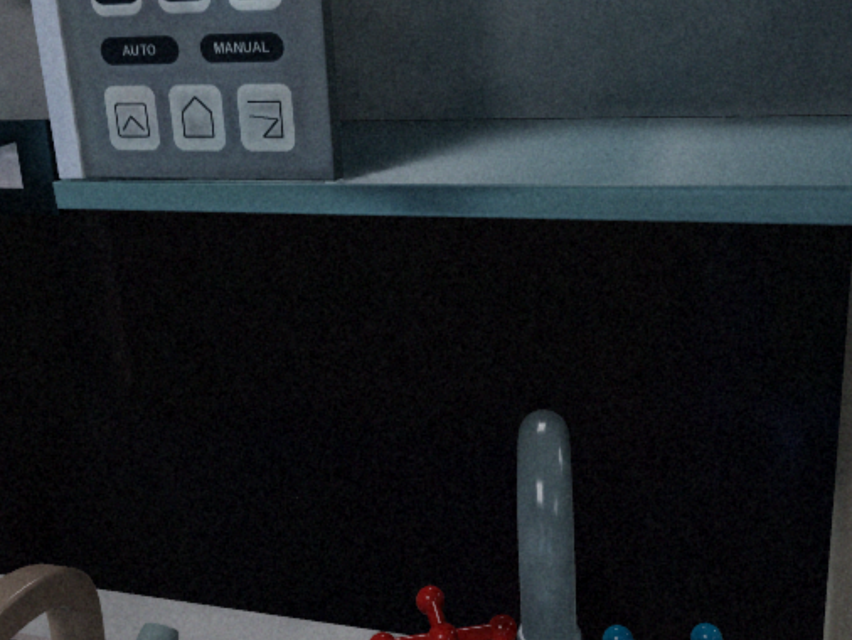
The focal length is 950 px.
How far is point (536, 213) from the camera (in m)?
0.24
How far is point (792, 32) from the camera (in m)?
0.32
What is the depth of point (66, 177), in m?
0.28
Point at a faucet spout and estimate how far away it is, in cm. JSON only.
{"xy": [556, 592], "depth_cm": 28.1}
